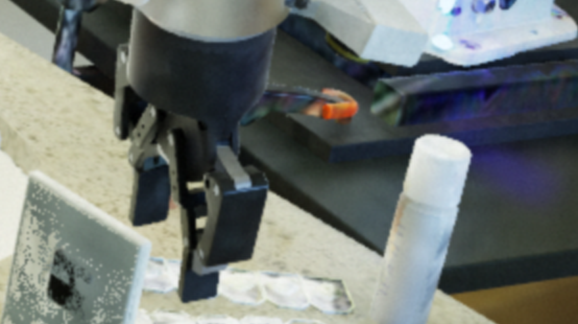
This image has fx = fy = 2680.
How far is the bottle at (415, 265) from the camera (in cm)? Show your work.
Actual size ≈ 3.4 cm
Edge pixels: (384, 257), (439, 272)
Apparent size = √((439 - 384)² + (272 - 257)²) = 57 px
Distance from the camera = focal length · actual size / apparent size = 2680 · 3.4 / 57 = 159.9 cm
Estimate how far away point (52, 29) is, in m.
2.043
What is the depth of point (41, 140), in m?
1.785
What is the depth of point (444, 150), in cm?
158.4
